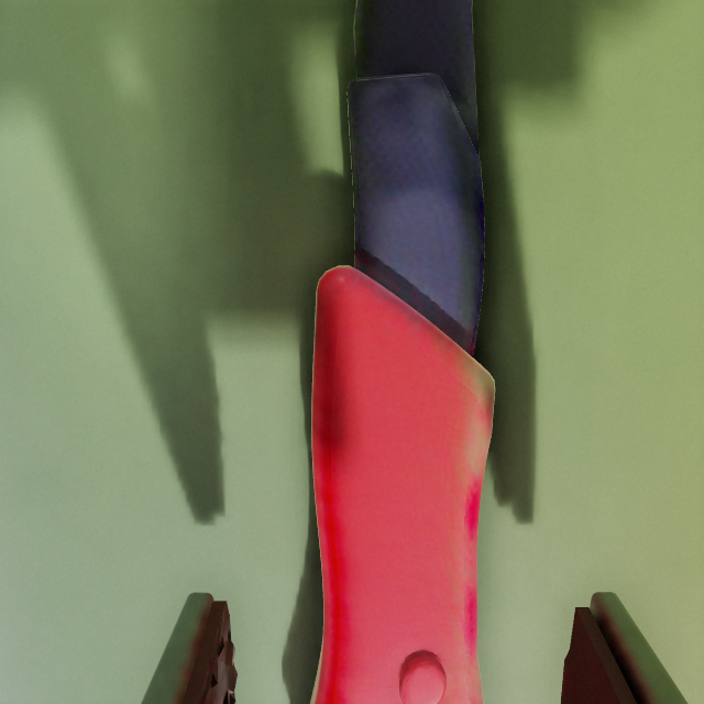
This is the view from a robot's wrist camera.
The red utility knife located at (x=398, y=540) closer than 0.15m to the lens?
[a] Yes [b] No
=> [a] Yes
Give me the range from the camera to the point at (x=455, y=257).
[a] 0.036m [b] 0.105m [c] 0.051m [d] 0.073m
=> [b] 0.105m
So is the point at (x=175, y=4) further from the camera than 0.07m, would you say?
[a] No [b] Yes
=> [b] Yes
Measure the straight-line distance from the point at (x=153, y=666) to the point at (x=455, y=257).
[a] 0.099m [b] 0.139m
=> [a] 0.099m
Is the point at (x=350, y=422) at less than 0.2m from the camera?
[a] No [b] Yes
=> [b] Yes
